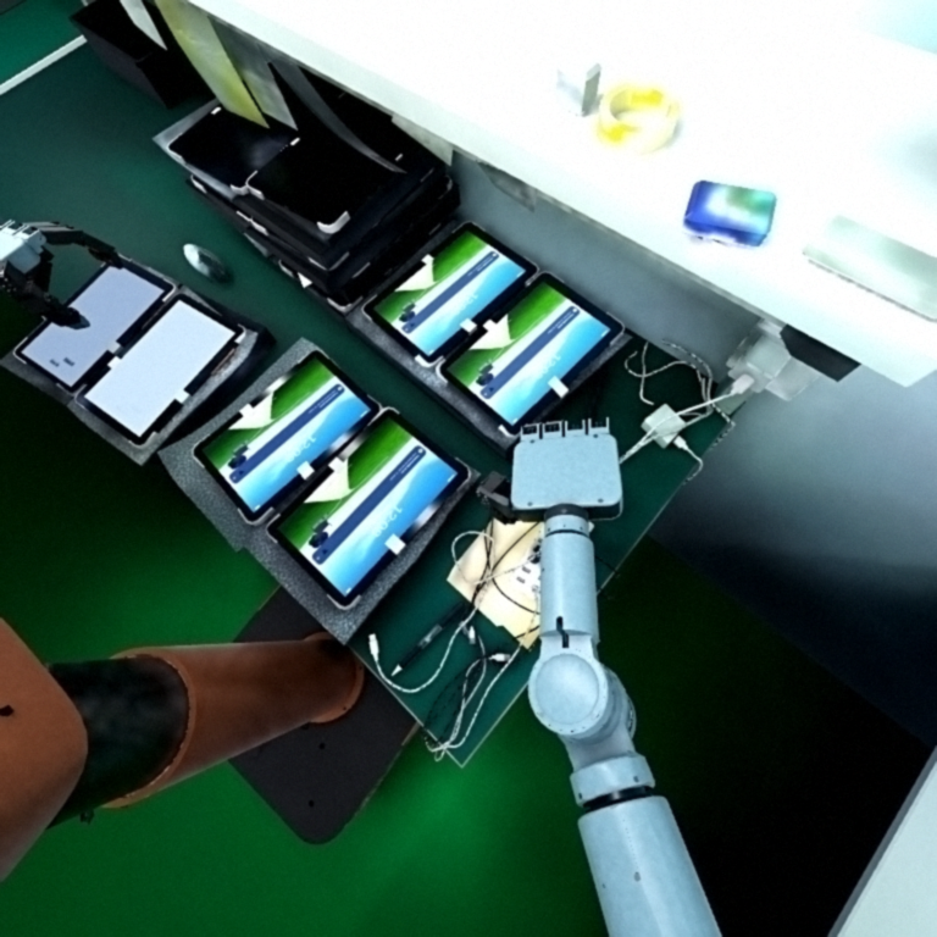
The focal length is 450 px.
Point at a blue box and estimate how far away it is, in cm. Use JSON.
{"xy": [722, 200], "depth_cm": 26.4}
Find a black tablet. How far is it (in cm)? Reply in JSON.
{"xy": [384, 460], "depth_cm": 62.3}
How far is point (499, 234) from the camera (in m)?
0.789
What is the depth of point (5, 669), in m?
0.318
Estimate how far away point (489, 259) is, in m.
0.732
